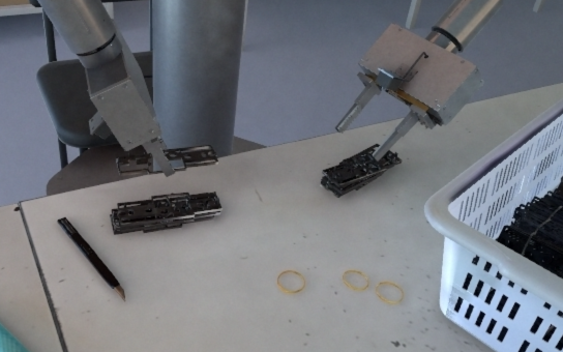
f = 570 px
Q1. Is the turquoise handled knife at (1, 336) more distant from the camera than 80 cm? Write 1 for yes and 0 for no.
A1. 0

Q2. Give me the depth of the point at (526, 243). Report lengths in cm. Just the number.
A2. 64.1

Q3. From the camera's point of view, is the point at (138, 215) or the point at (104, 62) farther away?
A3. point at (138, 215)

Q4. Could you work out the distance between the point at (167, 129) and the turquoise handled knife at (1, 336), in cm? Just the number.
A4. 58.3

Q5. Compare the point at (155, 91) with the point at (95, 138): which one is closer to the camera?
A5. point at (155, 91)

